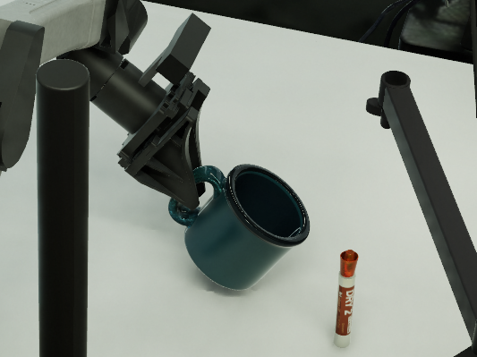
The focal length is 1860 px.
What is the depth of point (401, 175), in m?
2.130
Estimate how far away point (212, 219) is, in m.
1.908
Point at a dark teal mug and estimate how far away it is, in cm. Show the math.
Location: (260, 200)
Edges: (190, 256), (280, 178)
Apparent size = √((280 - 190)² + (256 - 178)²) = 119 px
True size ≈ 12.7 cm
Depth = focal length · true size / apparent size = 1860 · 12.7 / 119 = 198.5 cm
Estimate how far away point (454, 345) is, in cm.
191.3
